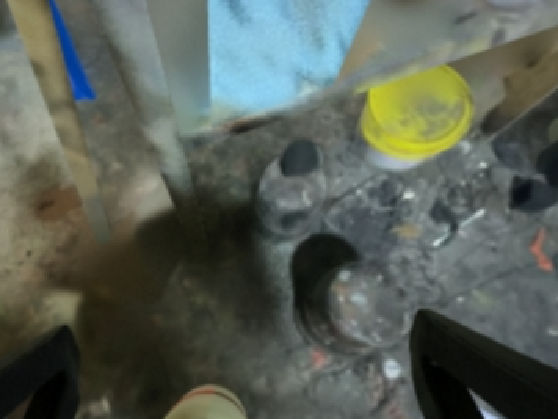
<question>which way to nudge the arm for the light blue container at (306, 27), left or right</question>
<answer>right</answer>
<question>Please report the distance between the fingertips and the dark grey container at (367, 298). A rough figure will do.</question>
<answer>22 cm</answer>
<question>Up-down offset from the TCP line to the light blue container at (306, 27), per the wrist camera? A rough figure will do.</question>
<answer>8 cm up</answer>
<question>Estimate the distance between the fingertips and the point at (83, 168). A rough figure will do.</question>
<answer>19 cm</answer>
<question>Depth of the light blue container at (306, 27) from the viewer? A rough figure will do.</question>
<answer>13 cm</answer>
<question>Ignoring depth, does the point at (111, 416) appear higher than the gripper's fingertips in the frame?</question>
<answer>no</answer>
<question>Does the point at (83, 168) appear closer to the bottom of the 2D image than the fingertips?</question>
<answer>no</answer>
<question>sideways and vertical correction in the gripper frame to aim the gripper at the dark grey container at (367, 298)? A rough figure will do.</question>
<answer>11 cm right, 11 cm down</answer>
